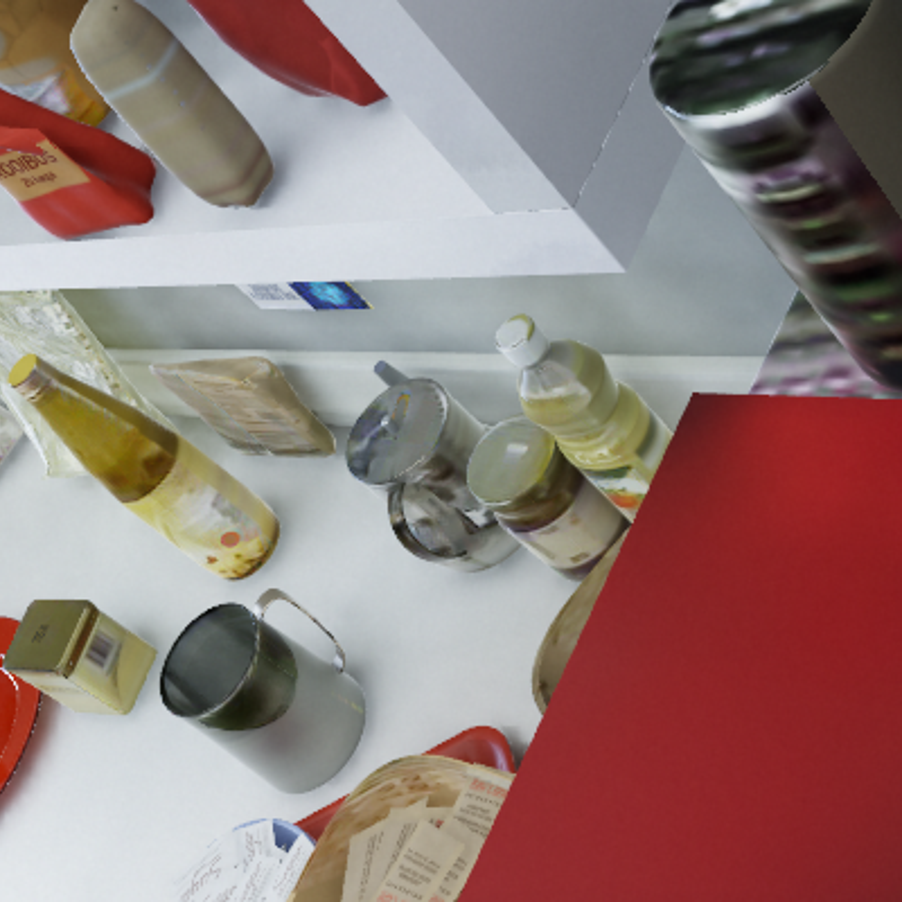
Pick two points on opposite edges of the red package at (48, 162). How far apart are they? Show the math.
True size ~ 5.5 cm
Endpoints: (27, 215), (67, 117)
Size in the image = sqrt((67 - 27)**2 + (215 - 117)**2) = 106 px
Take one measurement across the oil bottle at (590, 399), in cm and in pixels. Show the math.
True size ~ 5.4 cm
Endpoints: (554, 436), (612, 378)
Size in the image = sqrt((612 - 554)**2 + (436 - 378)**2) = 82 px
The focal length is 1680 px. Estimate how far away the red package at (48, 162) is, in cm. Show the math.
Depth = focal length * true size / size in the image = 1680 * 5.5 / 106 = 87.2 cm
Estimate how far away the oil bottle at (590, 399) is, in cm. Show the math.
Depth = focal length * true size / size in the image = 1680 * 5.4 / 82 = 110.6 cm
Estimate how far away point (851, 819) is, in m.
0.362
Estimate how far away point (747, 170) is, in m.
0.416
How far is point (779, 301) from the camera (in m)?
1.013
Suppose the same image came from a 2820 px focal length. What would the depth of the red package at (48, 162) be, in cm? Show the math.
Depth = focal length * true size / size in the image = 2820 * 5.5 / 106 = 146.3 cm
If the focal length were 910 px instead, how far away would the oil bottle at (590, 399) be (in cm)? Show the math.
Depth = focal length * true size / size in the image = 910 * 5.4 / 82 = 59.9 cm
